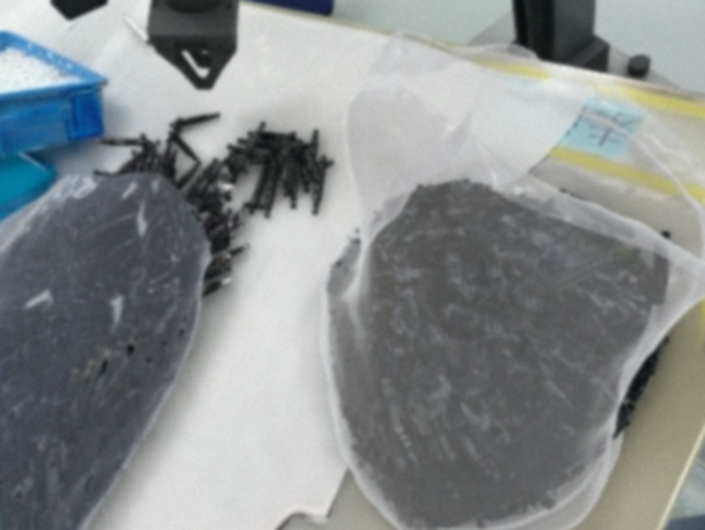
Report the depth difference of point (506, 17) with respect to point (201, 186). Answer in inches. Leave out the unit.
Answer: 35.0
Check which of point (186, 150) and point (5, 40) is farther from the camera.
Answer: point (5, 40)
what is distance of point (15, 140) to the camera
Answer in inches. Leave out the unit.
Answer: 21.2
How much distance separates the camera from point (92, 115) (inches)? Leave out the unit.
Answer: 23.1
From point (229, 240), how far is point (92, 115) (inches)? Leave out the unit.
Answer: 9.2
